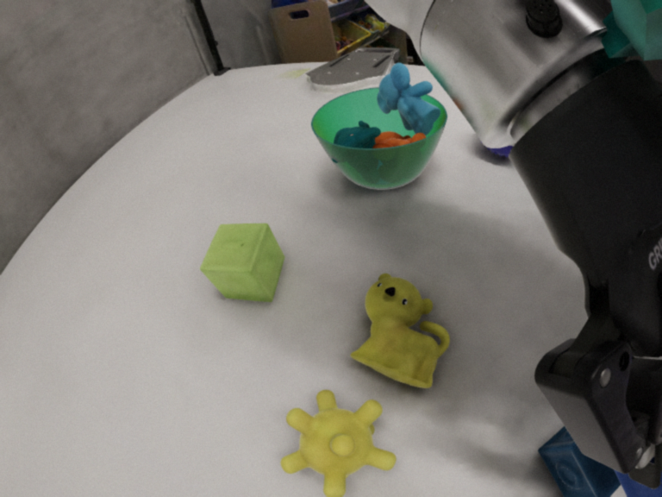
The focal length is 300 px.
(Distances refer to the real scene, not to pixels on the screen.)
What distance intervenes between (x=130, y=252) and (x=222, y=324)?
22.2 cm

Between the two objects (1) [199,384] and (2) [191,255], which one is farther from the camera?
(2) [191,255]

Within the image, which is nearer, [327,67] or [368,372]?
[368,372]

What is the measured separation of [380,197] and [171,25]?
94.2 cm

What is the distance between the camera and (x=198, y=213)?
392 millimetres

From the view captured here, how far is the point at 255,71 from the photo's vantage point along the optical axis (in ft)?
2.57

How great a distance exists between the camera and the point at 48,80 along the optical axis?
451 mm

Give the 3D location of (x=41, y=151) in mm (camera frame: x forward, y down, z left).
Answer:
(511, -259, 772)

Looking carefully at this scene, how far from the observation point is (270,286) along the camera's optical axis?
0.914 ft

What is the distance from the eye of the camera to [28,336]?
313 mm

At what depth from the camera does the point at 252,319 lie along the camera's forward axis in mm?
274

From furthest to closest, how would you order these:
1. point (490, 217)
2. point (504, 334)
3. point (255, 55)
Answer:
point (255, 55) > point (490, 217) > point (504, 334)

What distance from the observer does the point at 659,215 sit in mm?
48

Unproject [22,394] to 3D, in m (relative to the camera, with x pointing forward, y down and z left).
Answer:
(0.246, 0.223, 0.470)

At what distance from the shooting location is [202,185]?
0.43 m

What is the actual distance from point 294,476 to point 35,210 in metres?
0.91

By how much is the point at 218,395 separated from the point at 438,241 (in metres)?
0.25

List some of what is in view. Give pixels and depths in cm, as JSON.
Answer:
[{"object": "yellow animal figurine", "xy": [392, 361], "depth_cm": 19.5}, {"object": "lime green cube", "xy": [257, 251], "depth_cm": 25.4}, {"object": "yellow microbe shaped toy", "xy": [323, 433], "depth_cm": 15.4}, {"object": "light blue toy", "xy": [397, 84], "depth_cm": 30.4}]
